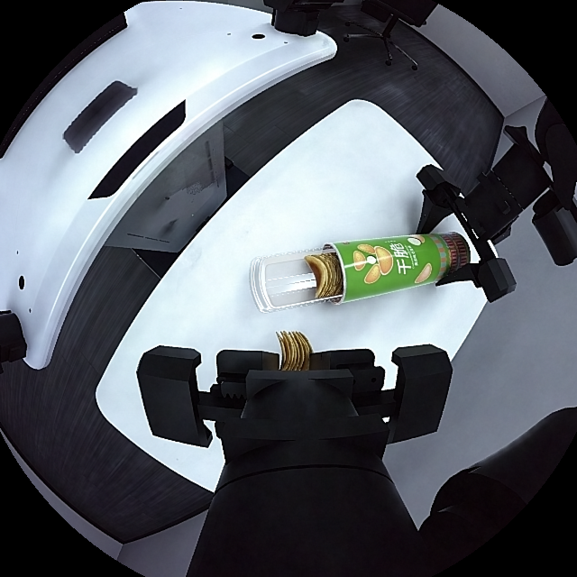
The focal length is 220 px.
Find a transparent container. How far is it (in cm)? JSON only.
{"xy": [295, 265], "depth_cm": 25.9}
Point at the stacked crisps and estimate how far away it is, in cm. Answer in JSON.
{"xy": [297, 351], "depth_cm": 18.6}
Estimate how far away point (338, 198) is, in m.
0.274
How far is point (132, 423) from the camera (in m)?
0.242
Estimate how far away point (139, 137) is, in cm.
15.6
